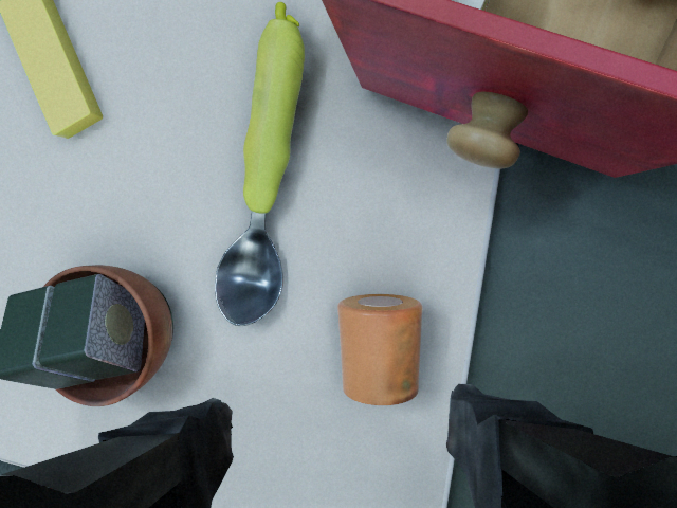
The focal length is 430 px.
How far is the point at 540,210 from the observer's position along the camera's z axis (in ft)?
0.632

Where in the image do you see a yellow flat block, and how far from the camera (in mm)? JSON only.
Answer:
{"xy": [29, 39], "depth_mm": 218}

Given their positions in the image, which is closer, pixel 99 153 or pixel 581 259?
pixel 581 259

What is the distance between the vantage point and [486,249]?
0.633 ft

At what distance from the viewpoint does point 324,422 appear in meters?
0.212

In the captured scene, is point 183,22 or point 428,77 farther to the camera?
point 183,22

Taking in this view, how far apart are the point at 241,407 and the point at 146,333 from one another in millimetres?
62

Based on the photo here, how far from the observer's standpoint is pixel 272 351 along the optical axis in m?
0.214

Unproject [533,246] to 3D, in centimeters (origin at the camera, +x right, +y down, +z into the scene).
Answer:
(8.8, -0.4, 19.4)

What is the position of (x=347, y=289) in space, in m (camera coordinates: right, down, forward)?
(0.004, 0.017, 0.205)

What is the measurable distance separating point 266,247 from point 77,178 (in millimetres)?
112

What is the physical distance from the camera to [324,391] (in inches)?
8.28

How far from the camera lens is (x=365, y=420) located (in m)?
0.208

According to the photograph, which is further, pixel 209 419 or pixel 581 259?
pixel 581 259

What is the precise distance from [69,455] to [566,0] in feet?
0.705

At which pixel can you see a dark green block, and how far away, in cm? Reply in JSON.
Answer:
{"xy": [20, 350], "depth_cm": 17.6}

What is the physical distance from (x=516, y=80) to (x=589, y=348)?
0.133 meters

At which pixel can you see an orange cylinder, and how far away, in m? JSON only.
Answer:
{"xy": [386, 348], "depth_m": 0.169}

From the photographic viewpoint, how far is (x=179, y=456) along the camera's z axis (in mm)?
80

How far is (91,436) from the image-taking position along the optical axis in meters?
0.237
